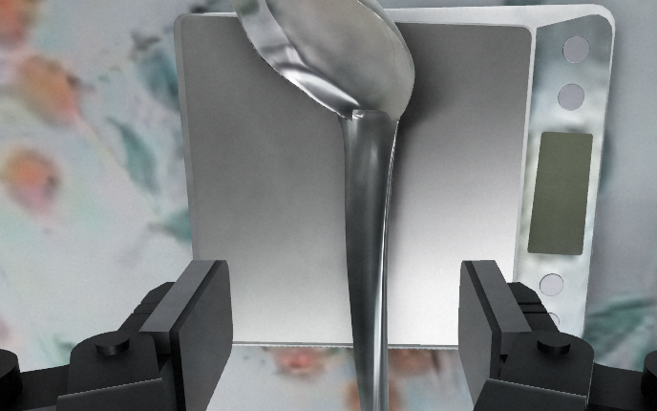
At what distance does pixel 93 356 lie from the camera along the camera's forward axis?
0.339ft

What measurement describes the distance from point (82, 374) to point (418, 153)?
11.9 cm

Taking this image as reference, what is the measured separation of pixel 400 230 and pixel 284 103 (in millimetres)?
49

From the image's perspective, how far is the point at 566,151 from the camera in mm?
197

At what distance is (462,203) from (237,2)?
8.2 cm

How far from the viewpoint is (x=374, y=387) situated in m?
0.208

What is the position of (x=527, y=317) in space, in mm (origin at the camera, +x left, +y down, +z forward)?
(-36, 21, 123)

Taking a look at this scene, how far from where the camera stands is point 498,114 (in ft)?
0.622

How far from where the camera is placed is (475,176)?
195 millimetres

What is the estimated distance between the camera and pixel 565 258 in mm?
206

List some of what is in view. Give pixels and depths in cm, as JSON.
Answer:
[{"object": "silver spoon", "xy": [323, 47], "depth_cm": 17.7}]

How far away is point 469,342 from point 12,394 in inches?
3.14

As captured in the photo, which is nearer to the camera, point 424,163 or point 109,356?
point 109,356

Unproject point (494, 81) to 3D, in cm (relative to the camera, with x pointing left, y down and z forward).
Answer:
(-4.5, -3.4, 18.7)

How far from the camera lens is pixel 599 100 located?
193 mm

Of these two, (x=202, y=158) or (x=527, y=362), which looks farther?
(x=202, y=158)

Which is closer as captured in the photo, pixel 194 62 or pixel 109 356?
pixel 109 356

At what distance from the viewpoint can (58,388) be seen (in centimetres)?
10.5
